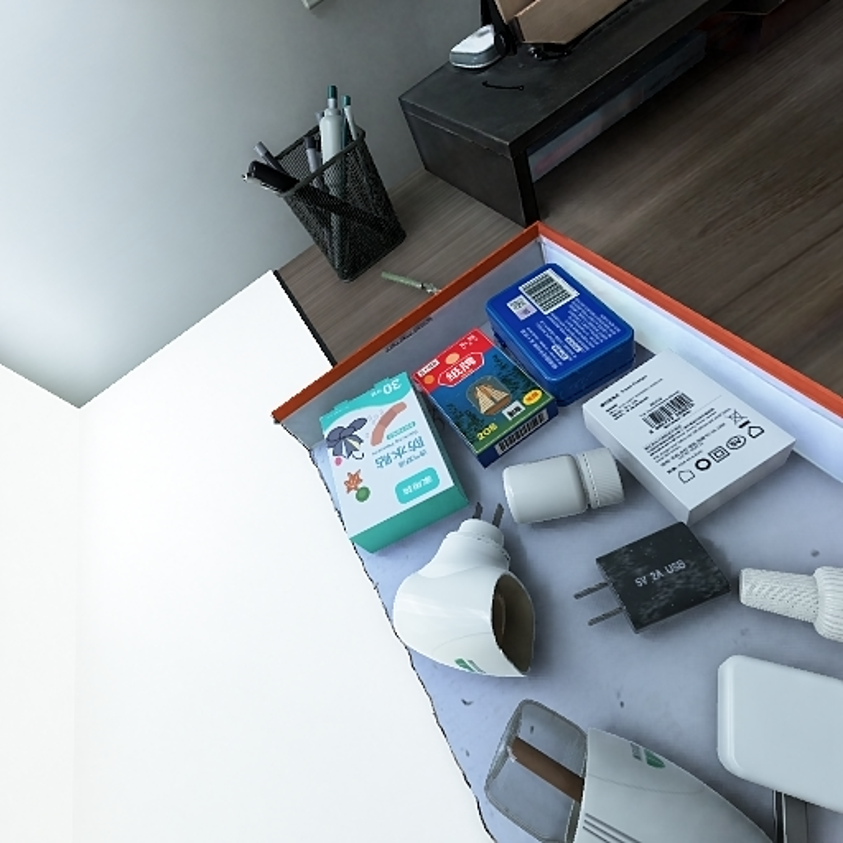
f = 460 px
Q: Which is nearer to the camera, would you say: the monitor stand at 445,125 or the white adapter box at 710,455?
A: white adapter box
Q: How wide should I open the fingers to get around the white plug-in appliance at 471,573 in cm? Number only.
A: 5.9
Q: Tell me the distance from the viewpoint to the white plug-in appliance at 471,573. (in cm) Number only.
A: 19.8
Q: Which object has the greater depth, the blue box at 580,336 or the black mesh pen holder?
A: black mesh pen holder
